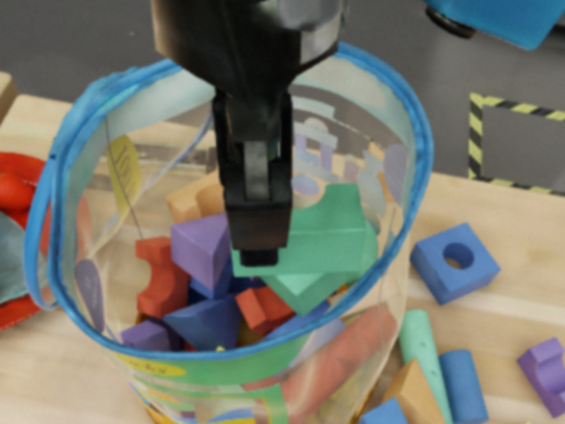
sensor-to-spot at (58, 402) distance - 587 mm
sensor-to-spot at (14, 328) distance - 635 mm
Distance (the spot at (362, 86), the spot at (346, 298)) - 229 mm
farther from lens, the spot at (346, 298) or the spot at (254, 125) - the spot at (346, 298)
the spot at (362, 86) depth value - 510 mm
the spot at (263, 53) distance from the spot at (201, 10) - 25 mm
